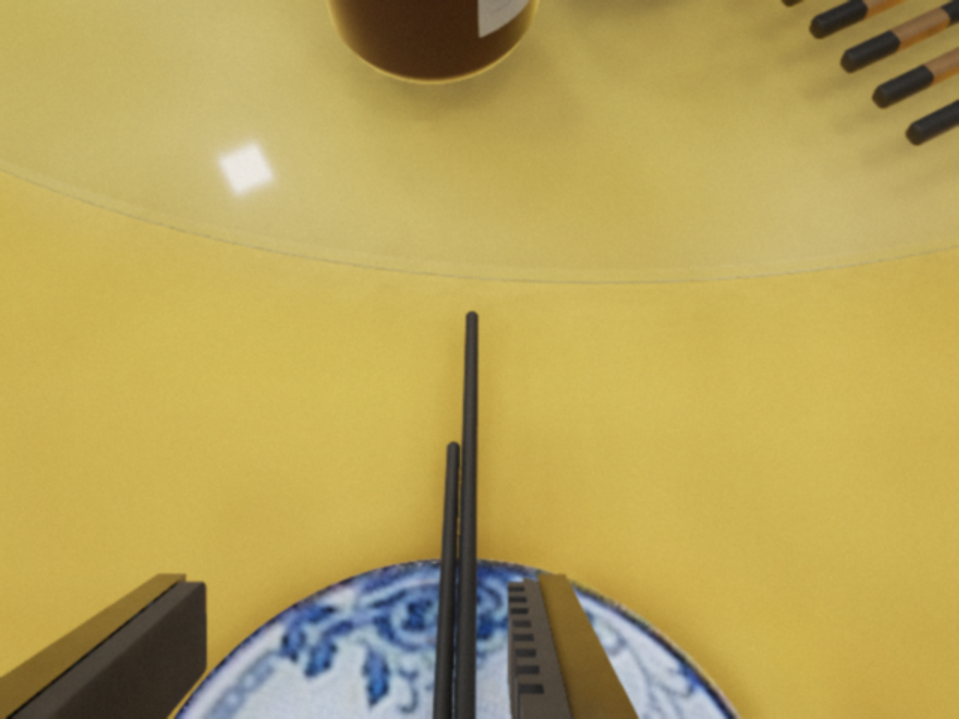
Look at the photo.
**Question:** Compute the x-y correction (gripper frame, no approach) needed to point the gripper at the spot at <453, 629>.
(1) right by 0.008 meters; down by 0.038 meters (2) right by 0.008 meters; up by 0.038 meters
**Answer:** (1) right by 0.008 meters; down by 0.038 meters

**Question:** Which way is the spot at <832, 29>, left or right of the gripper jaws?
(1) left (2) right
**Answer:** (2) right

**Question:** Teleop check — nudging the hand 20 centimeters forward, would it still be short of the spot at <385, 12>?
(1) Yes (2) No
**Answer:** (2) No

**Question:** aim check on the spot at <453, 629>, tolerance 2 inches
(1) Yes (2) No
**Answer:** (1) Yes

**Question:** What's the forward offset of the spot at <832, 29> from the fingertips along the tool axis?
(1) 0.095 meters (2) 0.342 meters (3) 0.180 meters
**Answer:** (3) 0.180 meters

